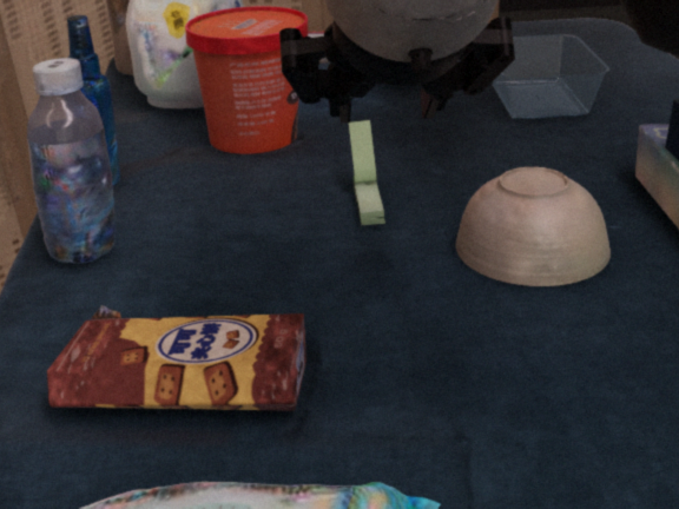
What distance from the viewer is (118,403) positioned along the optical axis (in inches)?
19.86

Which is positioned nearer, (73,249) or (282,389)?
(282,389)

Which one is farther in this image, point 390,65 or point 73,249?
point 73,249

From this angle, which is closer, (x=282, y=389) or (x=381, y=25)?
(x=381, y=25)

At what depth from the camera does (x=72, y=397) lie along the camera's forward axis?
0.51 metres

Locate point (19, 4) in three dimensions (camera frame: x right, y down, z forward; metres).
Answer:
(-0.465, -0.364, 1.282)

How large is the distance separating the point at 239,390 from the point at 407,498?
0.429 ft

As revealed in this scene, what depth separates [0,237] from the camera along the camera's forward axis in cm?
139.4

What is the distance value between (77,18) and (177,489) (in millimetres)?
480

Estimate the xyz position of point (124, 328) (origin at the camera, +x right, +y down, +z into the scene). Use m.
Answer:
(-0.134, 0.046, 0.551)

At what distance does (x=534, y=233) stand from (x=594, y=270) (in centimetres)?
5.7

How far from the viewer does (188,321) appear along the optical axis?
0.55 m

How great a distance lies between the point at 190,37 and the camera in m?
0.82

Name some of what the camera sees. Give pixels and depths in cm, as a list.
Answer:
- clear plastic bottle (61, 177): 64.1 cm
- red bucket (245, 81): 81.7 cm
- light green block (363, 192): 75.2 cm

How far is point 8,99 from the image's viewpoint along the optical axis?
4.401 feet

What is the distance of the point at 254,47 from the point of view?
0.79 m

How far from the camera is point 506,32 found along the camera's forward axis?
0.51 meters

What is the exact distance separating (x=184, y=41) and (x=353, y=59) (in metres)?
0.49
